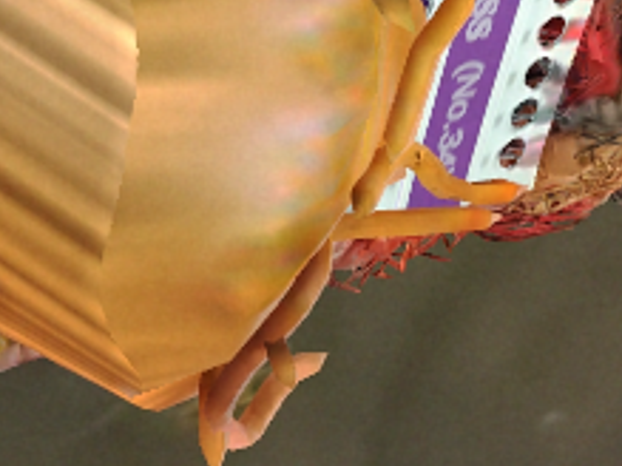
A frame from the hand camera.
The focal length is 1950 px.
The camera is separated from the ochre skein at [115, 24] by 5.0 in.
The segment joining the ochre skein at [115, 24] and the point at [44, 58] has a length of 0.3 in.
The point at [177, 430] appears at a camera distance of 61.7 in.
Depth-wise, of the point at [97, 373] and the point at [18, 456], the nearer is the point at [97, 373].
Along the camera's viewing axis, the point at [188, 302] is 5.6 in out.
The distance between the lens and the point at [467, 313] is 69.1 in.
The point at [44, 58] appears at a camera distance of 5.3 in.
